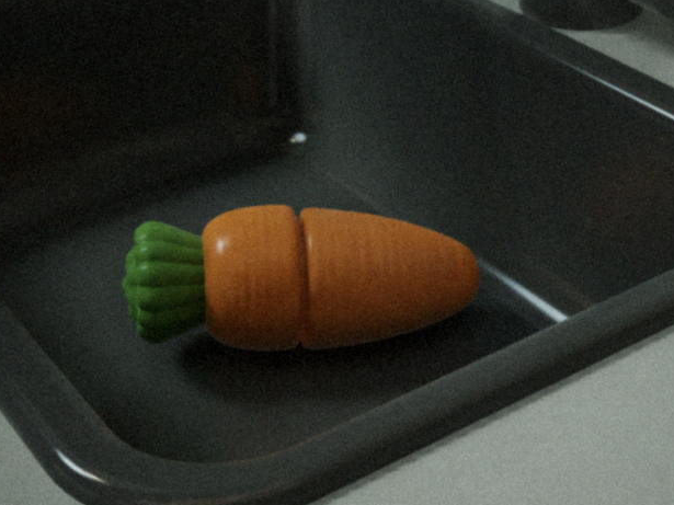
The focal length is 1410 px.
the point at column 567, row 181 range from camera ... 36.4 cm
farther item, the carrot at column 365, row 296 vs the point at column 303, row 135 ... the point at column 303, row 135
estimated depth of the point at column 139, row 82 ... 44.5 cm
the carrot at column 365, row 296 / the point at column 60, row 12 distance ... 14.5 cm
